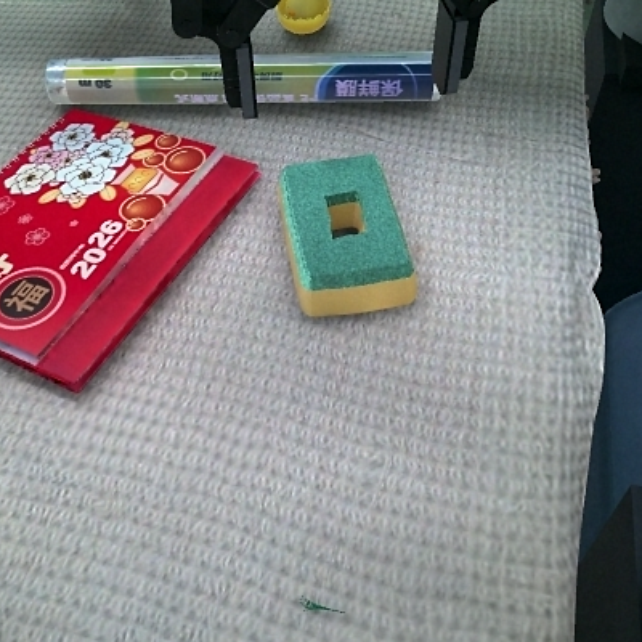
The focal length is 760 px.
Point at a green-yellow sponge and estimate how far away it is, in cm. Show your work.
Location: (352, 272)
Endpoints: (287, 245), (401, 225)
Size in the image = sqrt((401 - 287)**2 + (245 - 225)**2) = 116 px
Actual size ~ 6.9 cm
Depth = focal length * actual size / size in the image = 760 * 6.9 / 116 = 45.2 cm
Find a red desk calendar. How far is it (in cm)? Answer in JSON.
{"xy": [8, 291], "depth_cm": 45.9}
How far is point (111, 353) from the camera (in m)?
0.445
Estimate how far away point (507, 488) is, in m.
0.375
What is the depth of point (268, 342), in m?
0.445
